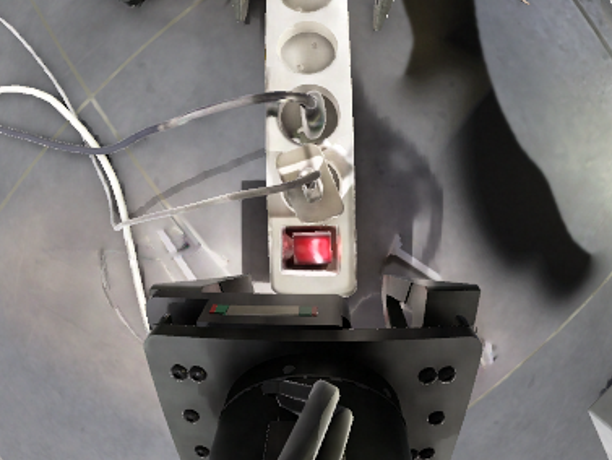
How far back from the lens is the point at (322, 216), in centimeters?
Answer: 17.7
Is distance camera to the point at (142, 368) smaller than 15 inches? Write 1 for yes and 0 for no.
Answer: 1
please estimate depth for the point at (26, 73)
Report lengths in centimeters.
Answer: 26.5
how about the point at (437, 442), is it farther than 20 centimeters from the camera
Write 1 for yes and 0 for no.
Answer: 0
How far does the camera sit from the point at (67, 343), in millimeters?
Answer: 285
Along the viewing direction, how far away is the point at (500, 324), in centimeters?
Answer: 27.8
